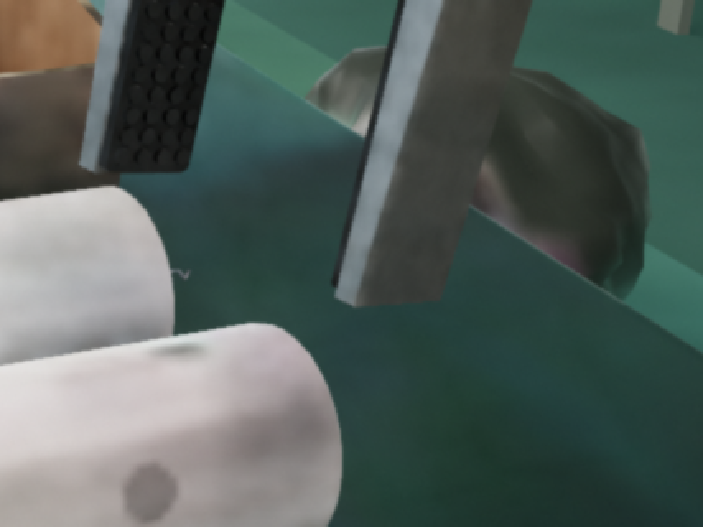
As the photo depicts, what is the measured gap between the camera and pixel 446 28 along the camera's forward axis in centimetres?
35.2

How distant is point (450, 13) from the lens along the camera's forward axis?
1.151 feet

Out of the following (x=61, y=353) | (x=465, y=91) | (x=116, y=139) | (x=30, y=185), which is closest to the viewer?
(x=465, y=91)

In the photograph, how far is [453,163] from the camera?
367 mm

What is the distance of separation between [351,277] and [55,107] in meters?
0.188

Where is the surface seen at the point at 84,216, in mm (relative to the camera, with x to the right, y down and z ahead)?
(-57, -10, 481)

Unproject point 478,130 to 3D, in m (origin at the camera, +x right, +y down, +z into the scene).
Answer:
(0.021, -0.022, 0.368)

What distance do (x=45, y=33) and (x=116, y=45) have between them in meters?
0.202

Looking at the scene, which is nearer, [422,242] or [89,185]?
[422,242]

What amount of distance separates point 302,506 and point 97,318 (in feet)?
0.248

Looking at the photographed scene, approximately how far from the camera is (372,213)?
0.360 meters

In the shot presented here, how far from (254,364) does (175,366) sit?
0.016 m

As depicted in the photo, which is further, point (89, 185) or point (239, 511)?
point (89, 185)

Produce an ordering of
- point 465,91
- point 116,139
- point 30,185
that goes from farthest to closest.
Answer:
point 30,185 → point 116,139 → point 465,91

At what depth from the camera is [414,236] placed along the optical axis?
1.205ft

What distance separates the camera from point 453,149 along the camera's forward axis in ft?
1.198

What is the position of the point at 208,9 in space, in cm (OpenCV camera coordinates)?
(-2.6, -4.6, 40.9)

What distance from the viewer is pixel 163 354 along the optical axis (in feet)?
1.375

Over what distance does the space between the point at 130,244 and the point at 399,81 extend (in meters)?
0.140

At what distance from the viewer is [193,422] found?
0.409 metres

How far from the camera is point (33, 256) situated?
469mm

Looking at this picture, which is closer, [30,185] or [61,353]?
[61,353]

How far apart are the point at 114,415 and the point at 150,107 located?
0.056 metres
